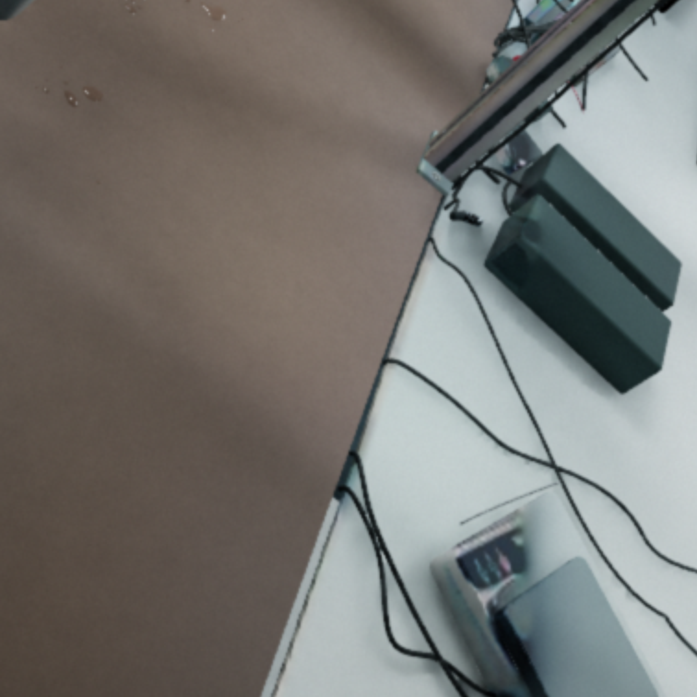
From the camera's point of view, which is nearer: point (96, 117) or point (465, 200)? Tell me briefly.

It's point (96, 117).

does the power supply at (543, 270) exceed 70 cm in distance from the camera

Yes.

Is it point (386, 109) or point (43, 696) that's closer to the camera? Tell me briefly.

The closer one is point (43, 696).

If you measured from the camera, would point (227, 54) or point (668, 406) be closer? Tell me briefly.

Point (227, 54) is in front.

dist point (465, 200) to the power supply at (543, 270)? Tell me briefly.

12.1 cm or so.

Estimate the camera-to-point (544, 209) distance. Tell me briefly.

The camera is 115.7 cm from point (544, 209).

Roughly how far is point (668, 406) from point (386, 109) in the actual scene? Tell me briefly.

About 43.1 cm.

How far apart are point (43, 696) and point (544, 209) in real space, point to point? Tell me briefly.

That's roughly 71.0 cm.

